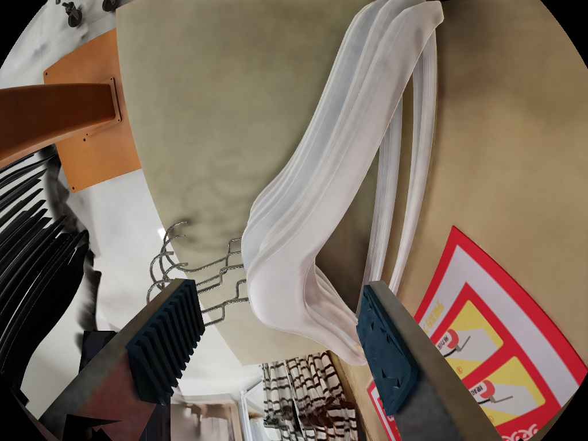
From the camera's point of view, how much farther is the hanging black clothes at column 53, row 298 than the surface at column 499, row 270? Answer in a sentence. From the viewpoint, the hanging black clothes at column 53, row 298 are farther than the surface at column 499, row 270 by approximately 0.516 m.
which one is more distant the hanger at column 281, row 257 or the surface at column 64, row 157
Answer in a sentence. Between the hanger at column 281, row 257 and the surface at column 64, row 157, the greater distance from the camera belongs to the surface at column 64, row 157.
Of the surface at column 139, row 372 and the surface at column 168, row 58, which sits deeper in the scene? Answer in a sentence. Between the surface at column 139, row 372 and the surface at column 168, row 58, the one lying at greater depth is the surface at column 168, row 58.
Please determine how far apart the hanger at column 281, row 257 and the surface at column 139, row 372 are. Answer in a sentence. Between the hanger at column 281, row 257 and the surface at column 139, row 372, the distance is 0.120 m.
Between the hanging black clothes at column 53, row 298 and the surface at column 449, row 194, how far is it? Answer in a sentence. The straight-line distance between the surface at column 449, row 194 and the hanging black clothes at column 53, row 298 is 1.602 m.
